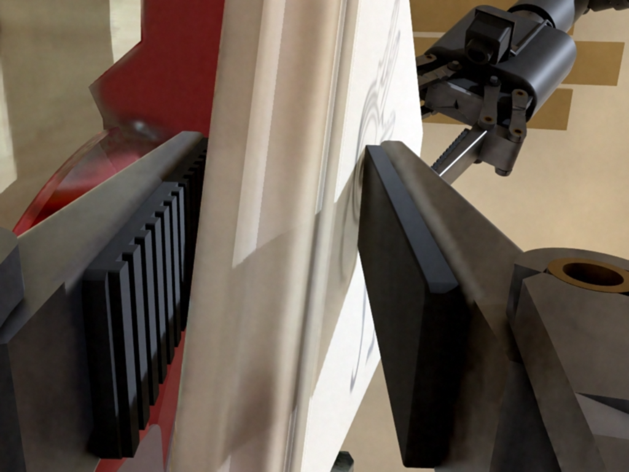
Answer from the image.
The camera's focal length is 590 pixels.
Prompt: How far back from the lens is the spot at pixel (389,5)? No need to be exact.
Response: 12 cm.

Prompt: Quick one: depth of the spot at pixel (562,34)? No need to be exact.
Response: 43 cm.

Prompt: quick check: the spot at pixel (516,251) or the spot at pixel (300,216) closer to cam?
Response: The spot at pixel (516,251).

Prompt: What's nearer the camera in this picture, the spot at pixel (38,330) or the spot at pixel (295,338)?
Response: The spot at pixel (38,330).

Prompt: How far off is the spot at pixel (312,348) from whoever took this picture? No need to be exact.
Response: 9 cm.

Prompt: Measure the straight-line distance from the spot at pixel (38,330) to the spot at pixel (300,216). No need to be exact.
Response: 5 cm.

